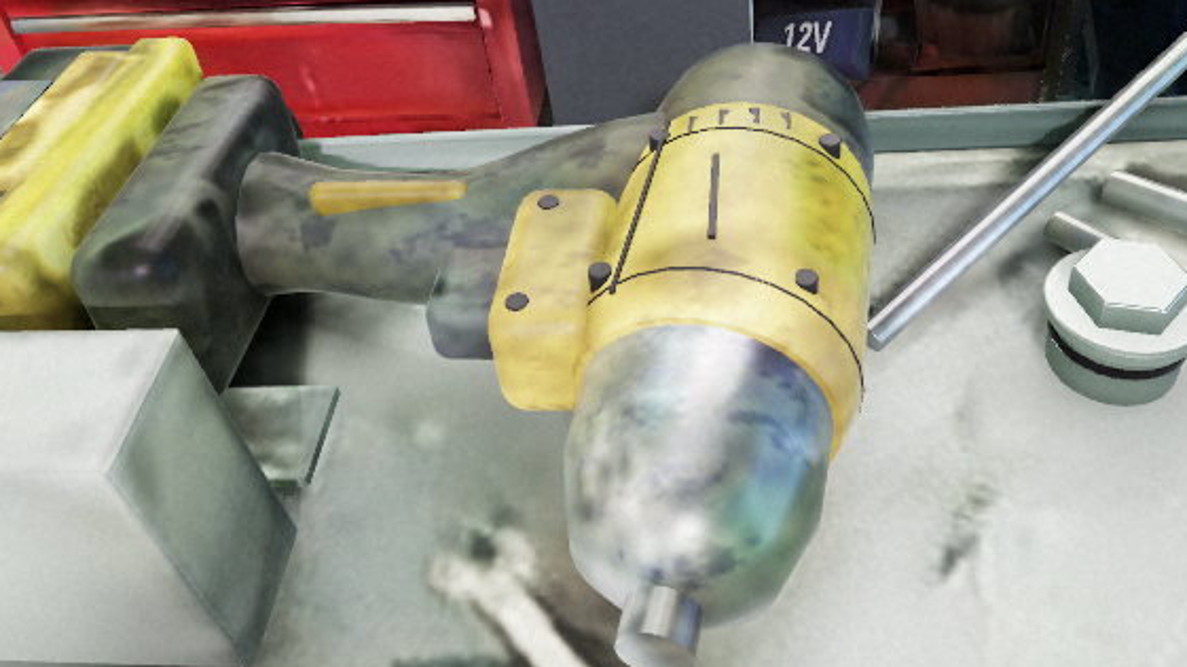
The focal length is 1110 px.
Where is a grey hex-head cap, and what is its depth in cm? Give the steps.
Position in the image: (1120, 289)
Opposite edges: (1060, 379), (1177, 262)
Size in pixels = √((1177 − 1060)² + (379 − 262)²) = 165 px
Real size ≈ 4.3 cm
Depth = focal length × real size ÷ size in pixels = 1110 × 4.3 ÷ 165 = 28.9 cm
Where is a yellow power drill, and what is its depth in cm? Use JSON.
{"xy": [680, 312], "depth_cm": 24.2}
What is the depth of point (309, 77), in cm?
140.3
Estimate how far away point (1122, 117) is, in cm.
34.9
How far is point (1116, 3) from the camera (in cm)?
156.0
